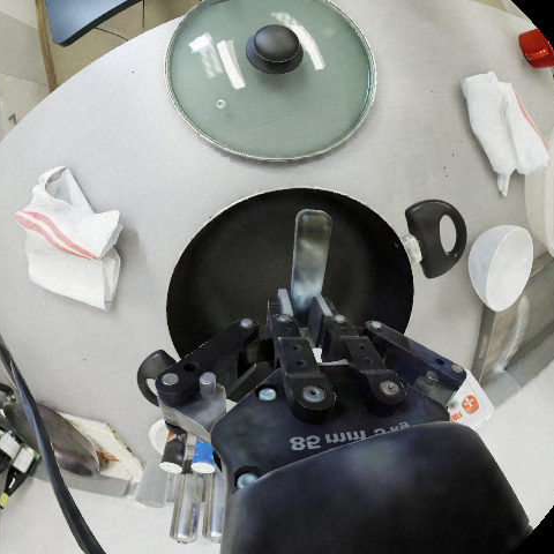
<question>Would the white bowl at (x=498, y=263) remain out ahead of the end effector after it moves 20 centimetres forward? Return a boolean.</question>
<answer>false</answer>
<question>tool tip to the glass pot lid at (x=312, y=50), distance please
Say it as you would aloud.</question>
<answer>twenty-six centimetres</answer>
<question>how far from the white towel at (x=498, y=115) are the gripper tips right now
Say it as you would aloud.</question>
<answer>forty-two centimetres</answer>
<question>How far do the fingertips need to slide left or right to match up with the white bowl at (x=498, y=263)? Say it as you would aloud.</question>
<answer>right thirty-nine centimetres</answer>
